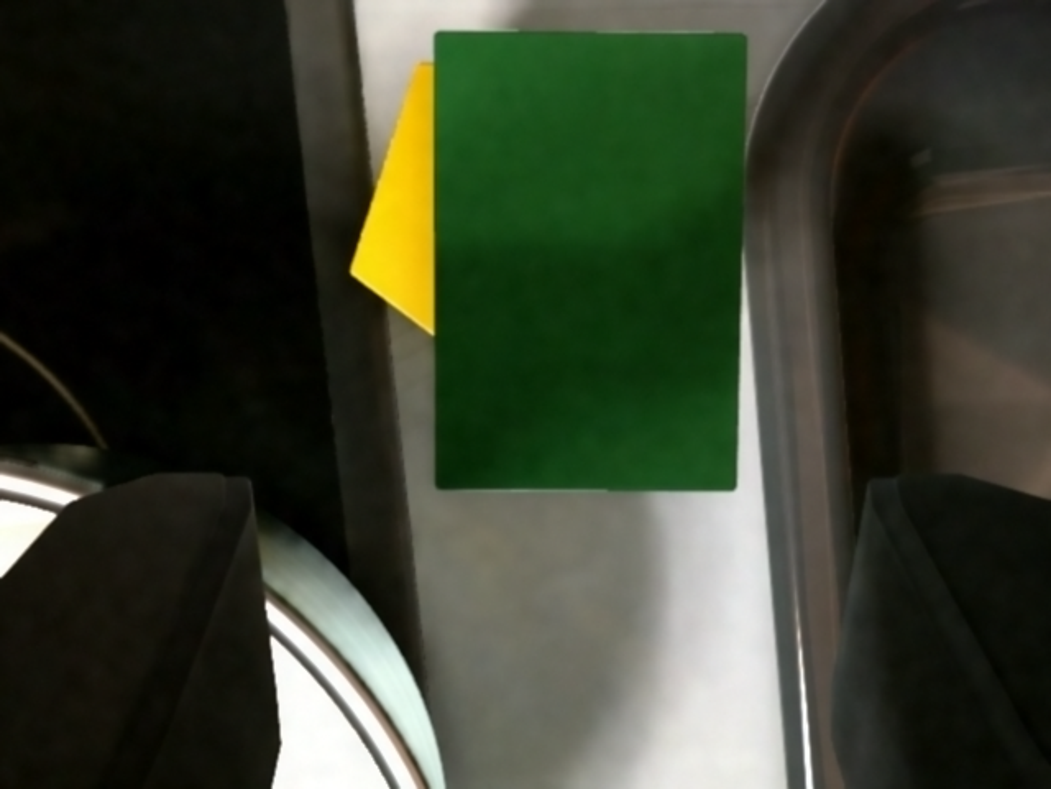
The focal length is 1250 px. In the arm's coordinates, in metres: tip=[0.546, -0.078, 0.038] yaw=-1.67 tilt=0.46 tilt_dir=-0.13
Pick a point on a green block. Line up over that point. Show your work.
Green block: pixel (532, 181)
Where the gripper would land: (533, 426)
Gap right in the image ≈ -0.002 m
Gap up in the image ≈ 0.031 m
Image right, in the arm's axes = (cos(yaw), sin(yaw)) = (cos(-1.67), sin(-1.67)) = (-0.099, -0.995)
Image up, in the arm's axes = (-sin(yaw), cos(yaw)) = (0.995, -0.099)
Move = gap right × image right + gap up × image up = -0.002 × (-0.099, -0.995) + 0.031 × (0.995, -0.099) = (0.031, -0.001) m
Target = tip + move = (0.546, -0.078) + (0.031, -0.001) = (0.577, -0.079) m
Length of the move = √(0.031² + (-0.001)²) = 0.031 m
Lined up already (within 0.02 m)? 0.031 ≥ 0.02, so no
